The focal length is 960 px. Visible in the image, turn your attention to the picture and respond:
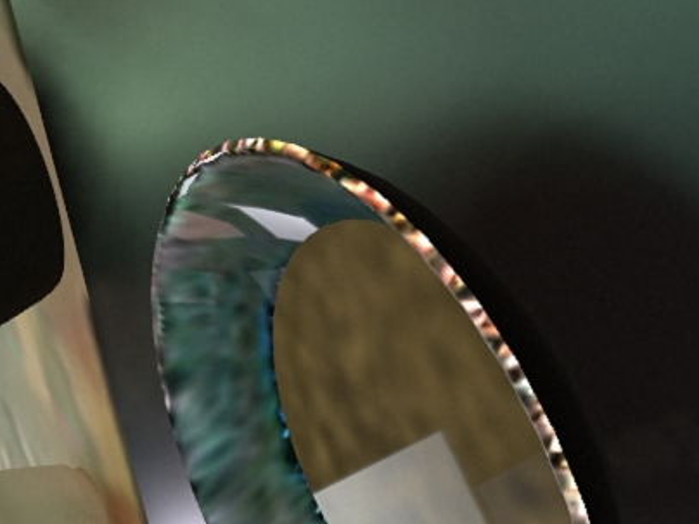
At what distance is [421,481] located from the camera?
0.390ft

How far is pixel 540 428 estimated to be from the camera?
7.8cm

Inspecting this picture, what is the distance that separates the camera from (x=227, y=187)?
117mm

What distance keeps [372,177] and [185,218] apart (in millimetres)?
38

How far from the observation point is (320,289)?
0.125m

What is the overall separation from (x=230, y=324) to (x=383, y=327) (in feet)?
0.104

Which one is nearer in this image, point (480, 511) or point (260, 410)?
point (480, 511)

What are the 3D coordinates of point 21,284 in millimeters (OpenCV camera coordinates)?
(-80, 6, 241)

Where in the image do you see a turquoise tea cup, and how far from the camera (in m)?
(360,445), 0.128 m

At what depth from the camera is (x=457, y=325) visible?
4.09 inches

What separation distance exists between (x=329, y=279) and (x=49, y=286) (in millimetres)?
150

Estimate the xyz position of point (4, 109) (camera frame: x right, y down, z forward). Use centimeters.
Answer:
(-8.2, -3.6, 23.8)

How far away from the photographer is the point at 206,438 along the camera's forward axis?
0.147 m

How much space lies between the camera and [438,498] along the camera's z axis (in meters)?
0.117

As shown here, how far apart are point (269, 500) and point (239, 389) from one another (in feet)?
0.059

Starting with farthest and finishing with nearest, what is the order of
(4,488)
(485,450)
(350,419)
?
(4,488) > (350,419) > (485,450)

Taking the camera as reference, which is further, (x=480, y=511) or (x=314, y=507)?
(x=314, y=507)

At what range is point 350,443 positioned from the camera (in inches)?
5.14
